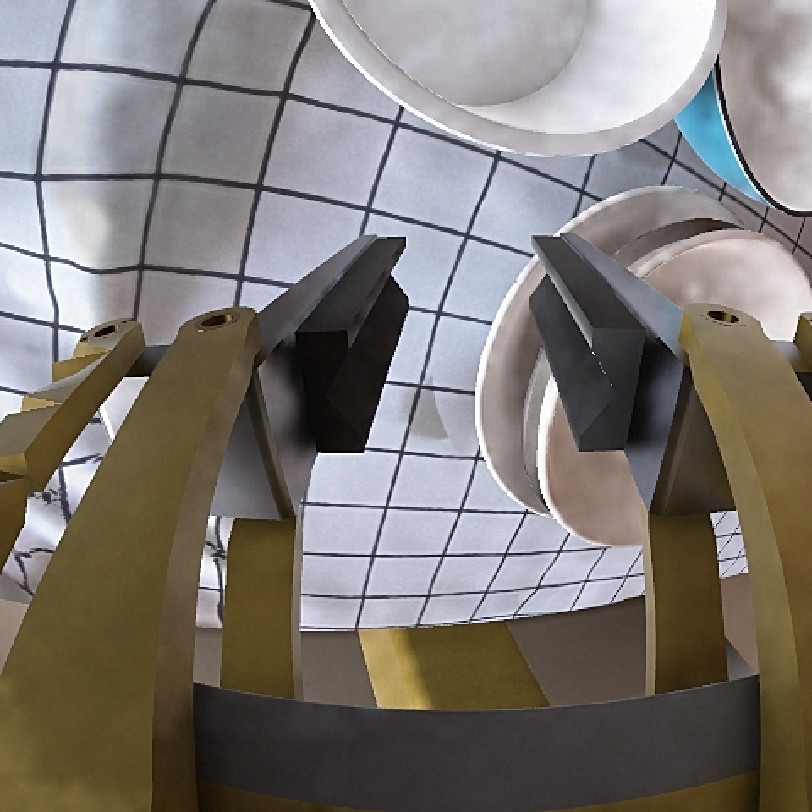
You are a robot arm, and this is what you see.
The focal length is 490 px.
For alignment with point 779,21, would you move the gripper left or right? right
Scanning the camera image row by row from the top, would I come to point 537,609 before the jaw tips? no
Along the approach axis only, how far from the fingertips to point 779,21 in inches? around 5.0 inches
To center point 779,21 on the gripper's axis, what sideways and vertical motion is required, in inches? right: 6.7 inches; up: 5.1 inches
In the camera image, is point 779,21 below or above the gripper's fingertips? above
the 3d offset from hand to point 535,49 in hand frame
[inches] right: 1.1 inches; up: 3.1 inches; forward: 3.8 inches
